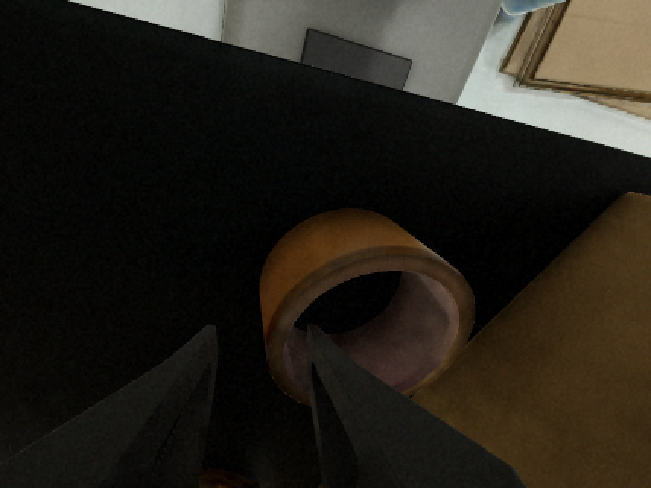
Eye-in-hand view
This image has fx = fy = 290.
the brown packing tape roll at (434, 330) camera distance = 5.4 in
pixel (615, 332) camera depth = 5.9 in
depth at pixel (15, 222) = 4.0 in
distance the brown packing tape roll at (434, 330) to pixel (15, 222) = 7.4 in
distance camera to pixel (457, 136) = 5.6 in
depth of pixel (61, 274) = 4.5 in
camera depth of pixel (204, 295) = 5.5 in
